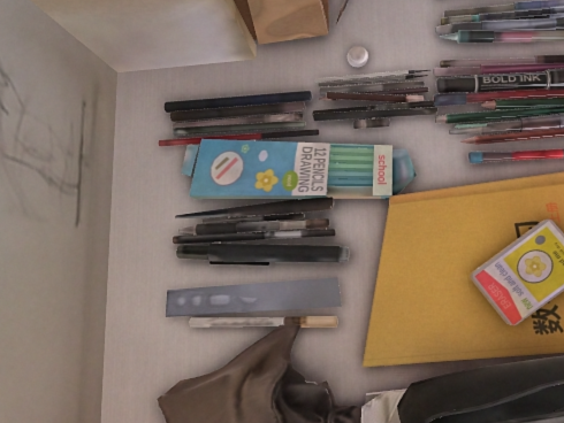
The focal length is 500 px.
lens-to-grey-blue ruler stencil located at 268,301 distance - 43.8 centimetres.
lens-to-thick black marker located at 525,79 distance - 41.5 centimetres.
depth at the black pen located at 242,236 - 44.9 centimetres.
